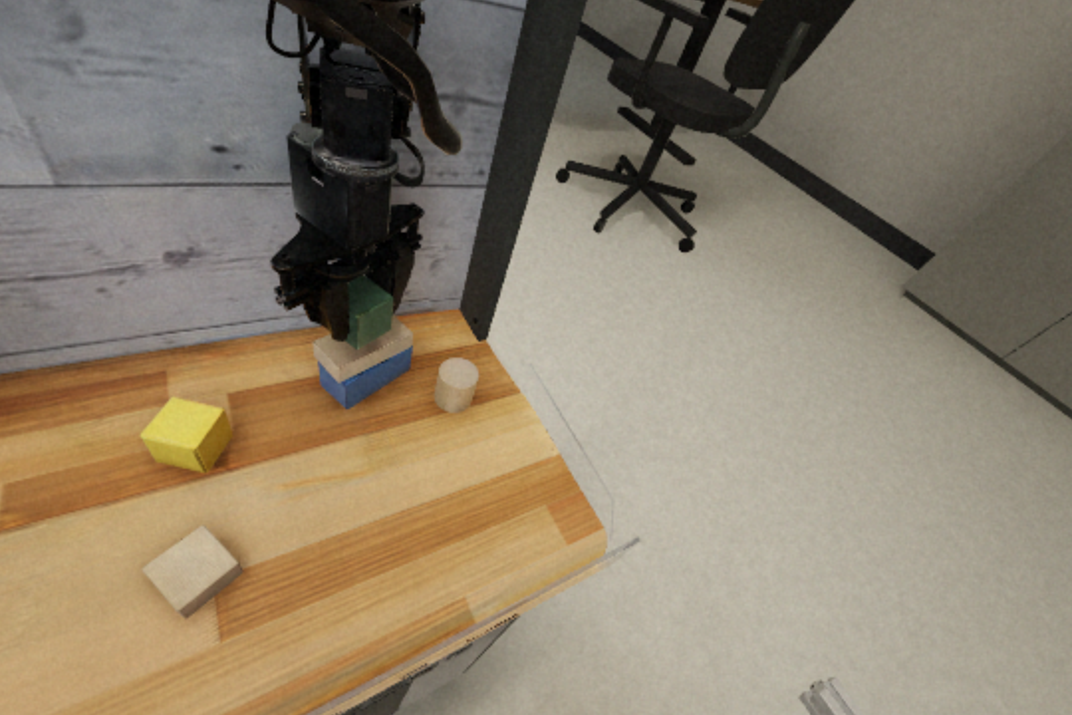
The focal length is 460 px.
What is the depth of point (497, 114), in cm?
30.2
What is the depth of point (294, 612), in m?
0.238
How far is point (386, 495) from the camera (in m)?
0.292
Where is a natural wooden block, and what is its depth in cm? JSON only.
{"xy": [195, 565], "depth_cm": 22.8}
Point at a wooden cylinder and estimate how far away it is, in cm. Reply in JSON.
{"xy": [459, 378], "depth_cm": 33.1}
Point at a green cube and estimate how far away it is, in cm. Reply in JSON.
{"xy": [364, 292], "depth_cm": 28.7}
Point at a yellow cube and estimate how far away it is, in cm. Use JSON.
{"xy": [171, 443], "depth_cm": 25.1}
